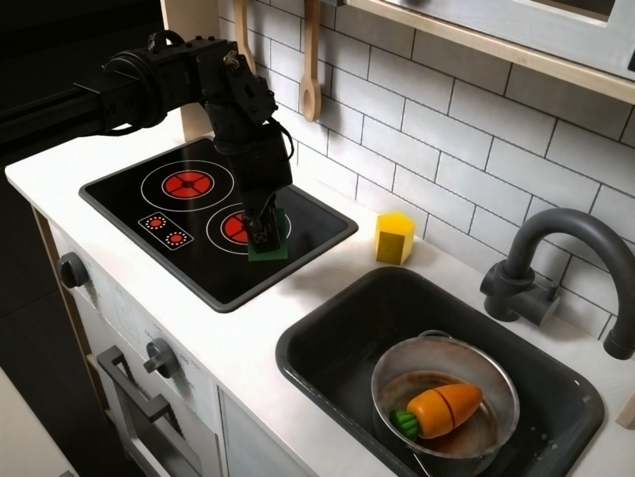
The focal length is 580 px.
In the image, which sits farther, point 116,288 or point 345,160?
point 345,160

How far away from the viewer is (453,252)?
606mm

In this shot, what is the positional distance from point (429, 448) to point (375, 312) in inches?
5.65

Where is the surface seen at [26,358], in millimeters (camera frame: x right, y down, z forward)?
(-589, 243, 1180)

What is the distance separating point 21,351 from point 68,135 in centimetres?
102.9

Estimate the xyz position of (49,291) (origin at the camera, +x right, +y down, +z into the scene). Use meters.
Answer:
(-0.610, 0.122, 1.329)

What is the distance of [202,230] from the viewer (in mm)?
625

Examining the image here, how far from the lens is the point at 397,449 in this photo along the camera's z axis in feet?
1.541

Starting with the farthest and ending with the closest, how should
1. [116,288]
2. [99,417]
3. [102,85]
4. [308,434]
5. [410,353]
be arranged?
[99,417], [116,288], [410,353], [308,434], [102,85]

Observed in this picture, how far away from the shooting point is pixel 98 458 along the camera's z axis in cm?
101.6

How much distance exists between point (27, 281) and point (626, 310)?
4.250 feet

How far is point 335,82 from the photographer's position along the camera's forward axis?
623 millimetres

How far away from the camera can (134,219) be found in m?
0.636

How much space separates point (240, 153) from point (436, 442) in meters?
0.298

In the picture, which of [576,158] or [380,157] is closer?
[576,158]

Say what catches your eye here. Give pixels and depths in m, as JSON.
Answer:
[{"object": "carrot", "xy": [458, 400], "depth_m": 0.496}, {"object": "wooden spoon", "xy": [310, 9], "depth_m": 0.570}, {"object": "oven knob", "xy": [168, 364], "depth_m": 0.559}, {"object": "tap lever", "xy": [539, 320], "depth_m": 0.506}, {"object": "yellow block", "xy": [389, 235], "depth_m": 0.576}, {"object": "tap spout", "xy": [616, 339], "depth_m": 0.427}]

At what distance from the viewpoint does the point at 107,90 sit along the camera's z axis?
33.6 centimetres

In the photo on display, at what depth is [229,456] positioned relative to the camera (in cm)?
57.8
